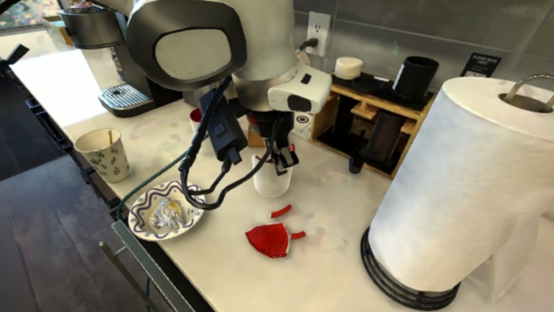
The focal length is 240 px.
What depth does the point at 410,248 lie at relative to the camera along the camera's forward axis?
333 millimetres

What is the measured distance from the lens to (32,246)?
4.401 feet

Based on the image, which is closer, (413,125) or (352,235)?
(352,235)

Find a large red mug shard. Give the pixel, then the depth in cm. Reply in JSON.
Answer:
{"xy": [275, 241], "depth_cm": 46.7}

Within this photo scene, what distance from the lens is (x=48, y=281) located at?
47.37 inches

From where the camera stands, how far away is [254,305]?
0.386 metres

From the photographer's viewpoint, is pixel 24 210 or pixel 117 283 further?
pixel 24 210

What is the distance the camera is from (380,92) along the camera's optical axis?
1.808ft

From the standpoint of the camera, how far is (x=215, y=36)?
0.221 metres

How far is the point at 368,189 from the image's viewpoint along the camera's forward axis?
1.918 feet

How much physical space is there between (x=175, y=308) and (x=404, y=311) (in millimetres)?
393

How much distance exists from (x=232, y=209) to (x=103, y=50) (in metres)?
1.348

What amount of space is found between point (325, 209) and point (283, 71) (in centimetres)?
35.2

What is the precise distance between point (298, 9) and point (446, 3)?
1.238 feet

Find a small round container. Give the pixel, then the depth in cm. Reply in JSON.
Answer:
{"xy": [346, 65], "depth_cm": 58.2}

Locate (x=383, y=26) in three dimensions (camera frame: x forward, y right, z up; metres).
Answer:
(0.584, 0.260, 0.318)

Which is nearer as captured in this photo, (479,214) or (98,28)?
(479,214)

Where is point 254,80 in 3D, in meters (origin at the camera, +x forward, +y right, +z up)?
(0.283, -0.027, 0.089)

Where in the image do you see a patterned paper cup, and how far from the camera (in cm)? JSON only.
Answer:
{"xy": [93, 148], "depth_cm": 55.6}

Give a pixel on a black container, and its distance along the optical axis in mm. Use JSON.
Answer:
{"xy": [404, 87], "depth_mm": 513}

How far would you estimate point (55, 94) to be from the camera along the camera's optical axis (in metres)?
0.911
